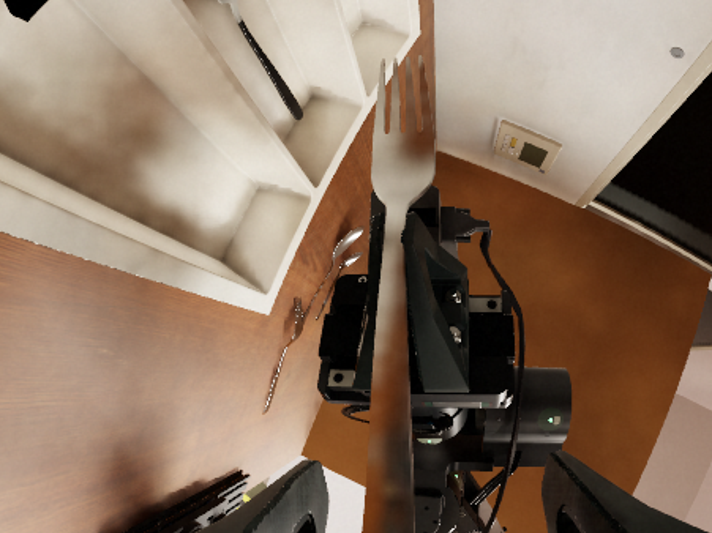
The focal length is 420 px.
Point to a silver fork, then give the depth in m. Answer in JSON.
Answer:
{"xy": [393, 477], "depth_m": 0.123}

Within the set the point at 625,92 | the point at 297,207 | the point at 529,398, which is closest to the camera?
the point at 529,398

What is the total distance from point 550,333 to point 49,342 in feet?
2.920

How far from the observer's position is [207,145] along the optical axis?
281 millimetres

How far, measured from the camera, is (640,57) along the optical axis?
0.415 m

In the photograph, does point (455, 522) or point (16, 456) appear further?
point (455, 522)

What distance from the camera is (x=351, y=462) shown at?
87.9 centimetres

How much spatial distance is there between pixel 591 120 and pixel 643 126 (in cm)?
9.1

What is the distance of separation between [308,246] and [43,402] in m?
0.370

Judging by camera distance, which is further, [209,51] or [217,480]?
[217,480]

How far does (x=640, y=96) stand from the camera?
47.7cm

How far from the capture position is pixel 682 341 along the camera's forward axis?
75.6cm

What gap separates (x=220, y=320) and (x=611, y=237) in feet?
2.851

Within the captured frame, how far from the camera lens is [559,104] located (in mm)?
607

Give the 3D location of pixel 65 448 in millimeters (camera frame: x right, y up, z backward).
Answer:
(-210, -115, -227)

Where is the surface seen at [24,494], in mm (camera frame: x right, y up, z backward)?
(-230, -135, -190)

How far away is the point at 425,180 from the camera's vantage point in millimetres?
159

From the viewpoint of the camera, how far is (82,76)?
0.542 ft
